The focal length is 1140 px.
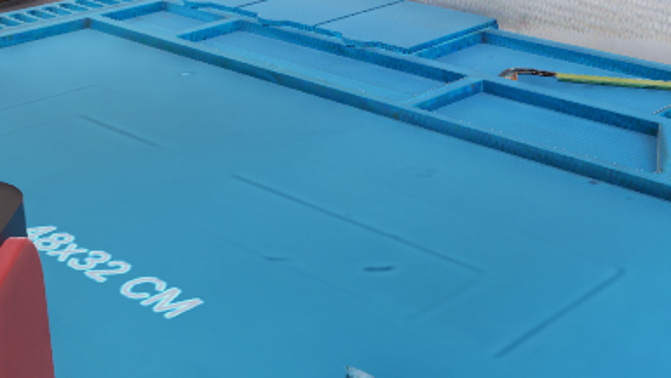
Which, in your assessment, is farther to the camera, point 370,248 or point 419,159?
point 419,159

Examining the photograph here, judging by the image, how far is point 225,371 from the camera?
0.209m

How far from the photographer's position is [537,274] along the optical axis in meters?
0.239

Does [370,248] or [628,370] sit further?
[370,248]

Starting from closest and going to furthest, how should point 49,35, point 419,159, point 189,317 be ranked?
point 189,317 → point 419,159 → point 49,35

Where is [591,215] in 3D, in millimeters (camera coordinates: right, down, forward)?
(61, 6, 266)

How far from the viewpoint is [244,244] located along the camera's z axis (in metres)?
0.257

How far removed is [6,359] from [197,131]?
19.5cm

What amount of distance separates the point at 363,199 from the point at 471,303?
0.058 m

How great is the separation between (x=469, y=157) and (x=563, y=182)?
0.029 meters

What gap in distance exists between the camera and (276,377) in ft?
0.677

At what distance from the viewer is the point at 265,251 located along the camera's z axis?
254 millimetres

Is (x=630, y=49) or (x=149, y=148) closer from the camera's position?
(x=149, y=148)

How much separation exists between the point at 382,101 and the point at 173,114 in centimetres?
6.3

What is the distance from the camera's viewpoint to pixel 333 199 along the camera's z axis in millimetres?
279

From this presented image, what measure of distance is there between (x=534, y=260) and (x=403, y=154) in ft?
0.229

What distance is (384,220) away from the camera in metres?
0.267

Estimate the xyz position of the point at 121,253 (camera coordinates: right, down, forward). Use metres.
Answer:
(-0.047, 0.014, 0.255)

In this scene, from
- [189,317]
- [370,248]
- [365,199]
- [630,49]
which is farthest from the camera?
[630,49]

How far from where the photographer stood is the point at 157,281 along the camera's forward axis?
242mm

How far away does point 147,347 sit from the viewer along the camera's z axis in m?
0.218

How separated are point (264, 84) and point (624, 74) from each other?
117 millimetres

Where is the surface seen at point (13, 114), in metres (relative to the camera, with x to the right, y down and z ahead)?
(-0.096, -0.022, 0.345)
